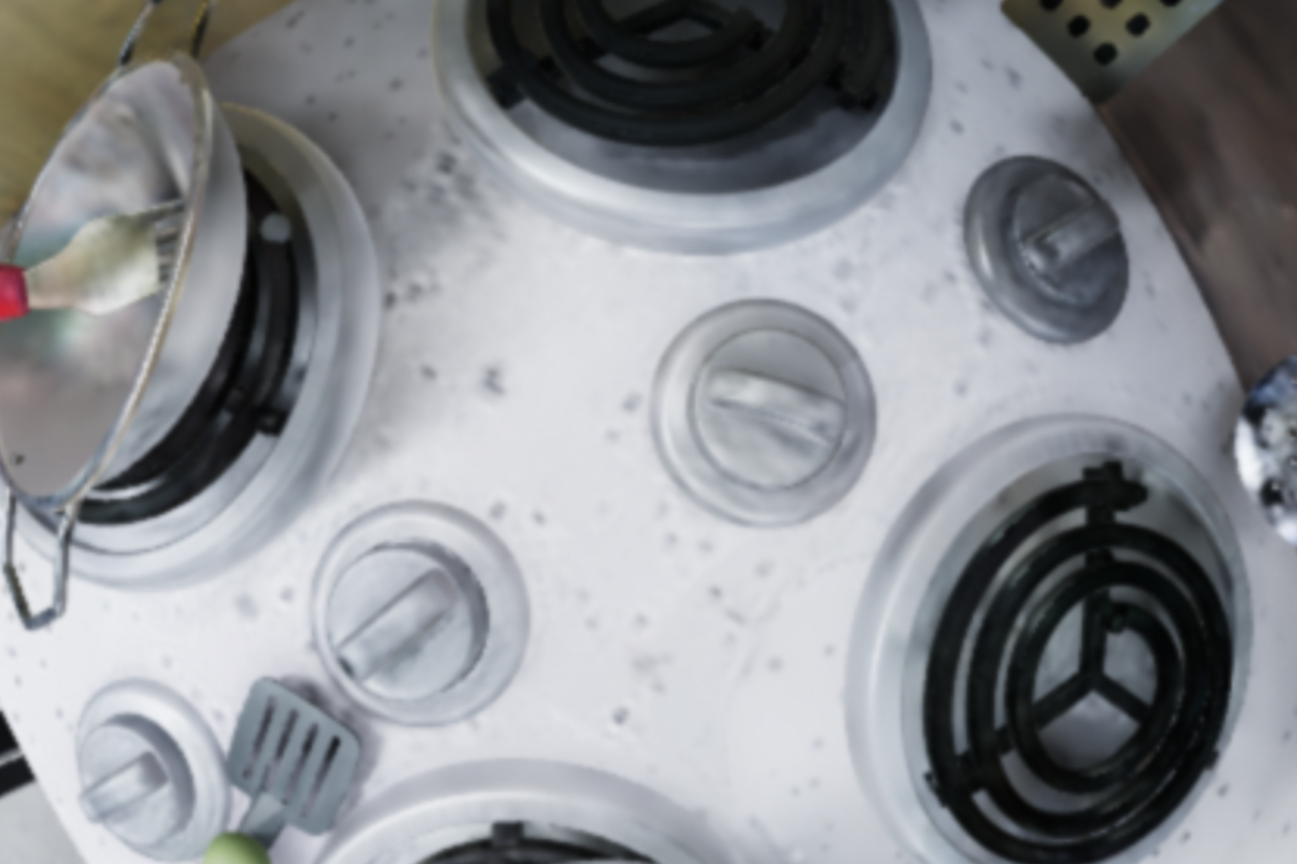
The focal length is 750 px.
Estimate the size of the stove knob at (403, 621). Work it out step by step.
Actual span ≈ 3.6 cm
Opposite edges: (403, 543), (403, 701)
Span in the image = 701 - 543 = 158 px
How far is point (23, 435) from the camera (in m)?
0.13
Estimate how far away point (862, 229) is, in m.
0.17
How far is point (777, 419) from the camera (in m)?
0.15
